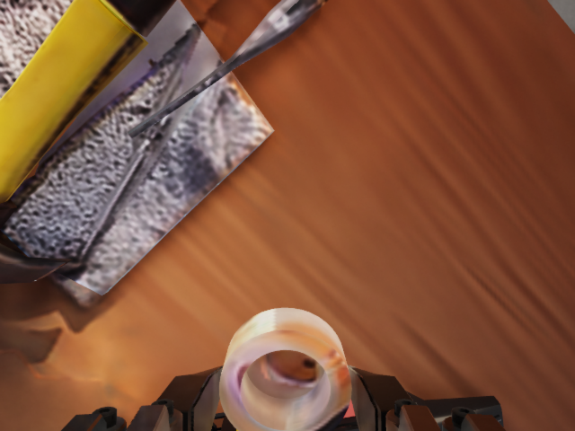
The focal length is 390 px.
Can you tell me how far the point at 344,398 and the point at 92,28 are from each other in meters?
0.18

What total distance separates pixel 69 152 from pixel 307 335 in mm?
157

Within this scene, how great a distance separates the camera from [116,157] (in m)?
0.20

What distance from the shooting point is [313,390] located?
6.55 inches

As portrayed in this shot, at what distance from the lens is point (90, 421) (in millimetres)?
82

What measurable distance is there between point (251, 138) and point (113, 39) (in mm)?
75

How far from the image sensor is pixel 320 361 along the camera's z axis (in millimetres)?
144

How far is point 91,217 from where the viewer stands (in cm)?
21.1

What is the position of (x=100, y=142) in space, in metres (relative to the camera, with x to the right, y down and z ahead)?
(-0.097, -0.038, 0.203)

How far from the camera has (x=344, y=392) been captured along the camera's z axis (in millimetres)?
147

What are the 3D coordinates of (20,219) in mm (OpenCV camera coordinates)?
(-145, 2, 213)

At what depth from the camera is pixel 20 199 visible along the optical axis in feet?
0.70

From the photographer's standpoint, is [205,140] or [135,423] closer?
[135,423]

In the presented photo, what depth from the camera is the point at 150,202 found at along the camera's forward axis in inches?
8.09

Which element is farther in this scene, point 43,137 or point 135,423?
point 43,137

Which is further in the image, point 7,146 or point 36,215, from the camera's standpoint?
point 36,215

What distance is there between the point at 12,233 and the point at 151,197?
8.1cm
